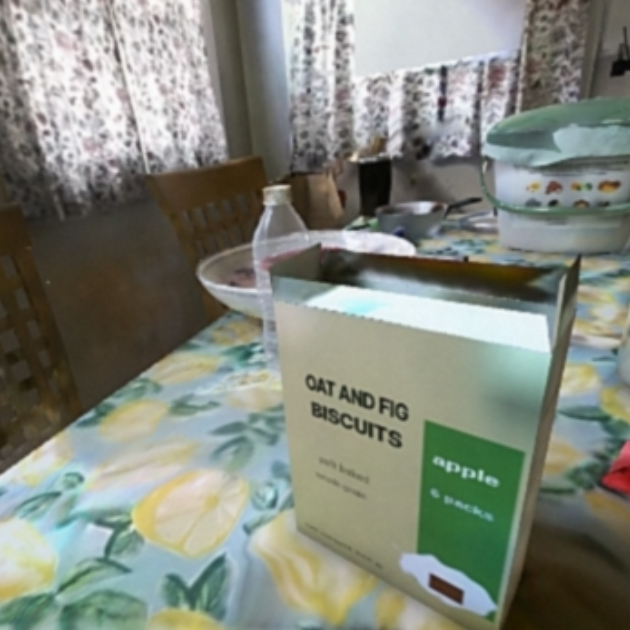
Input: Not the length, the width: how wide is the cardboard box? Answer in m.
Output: 0.135 m
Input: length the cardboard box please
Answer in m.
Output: 0.191 m
